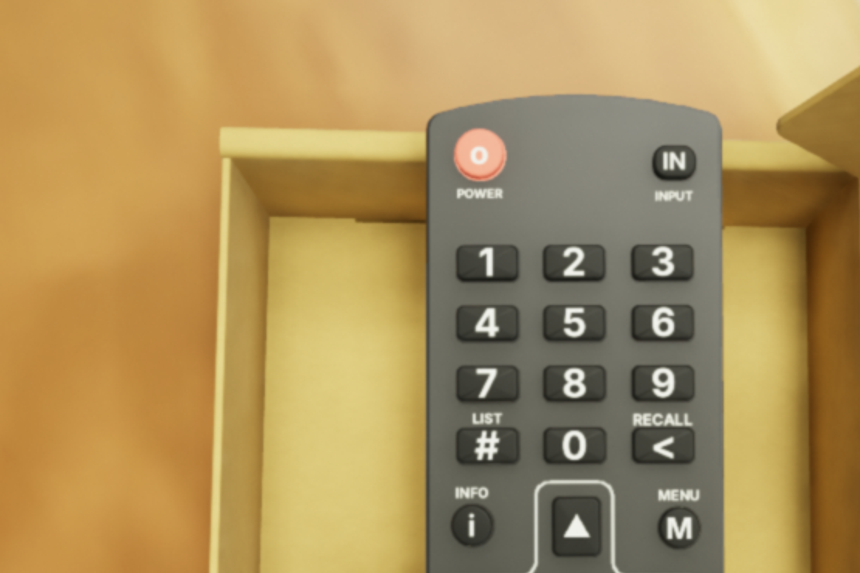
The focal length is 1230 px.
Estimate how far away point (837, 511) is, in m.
0.243
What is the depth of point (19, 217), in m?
0.262
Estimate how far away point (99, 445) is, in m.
0.259
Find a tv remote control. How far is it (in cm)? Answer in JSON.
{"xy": [516, 189], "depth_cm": 20.0}
